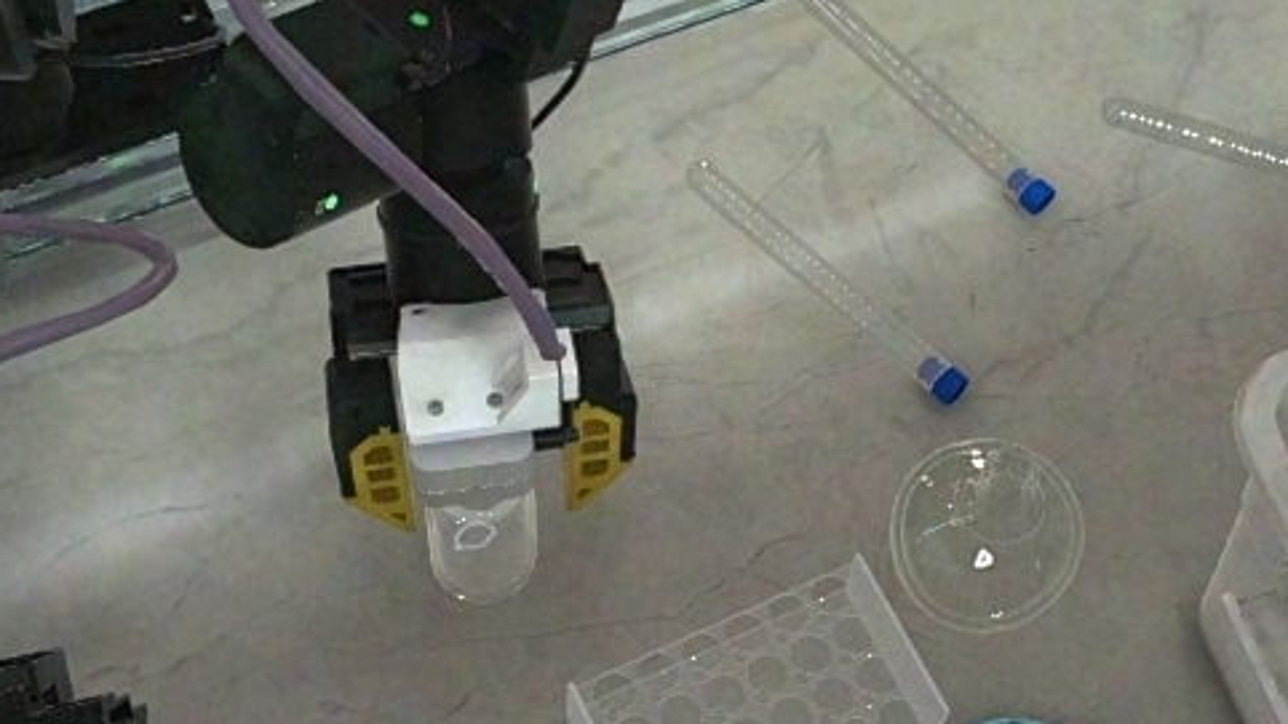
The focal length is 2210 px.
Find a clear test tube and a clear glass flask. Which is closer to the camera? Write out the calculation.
Clear test tube: pixel (824, 287), depth: about 97.2 cm
Clear glass flask: pixel (998, 530), depth: about 86.3 cm
Compare the depths: 86.3 < 97.2
Closer: clear glass flask
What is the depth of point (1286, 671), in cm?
77.0
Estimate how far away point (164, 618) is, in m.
0.89
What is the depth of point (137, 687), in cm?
87.7
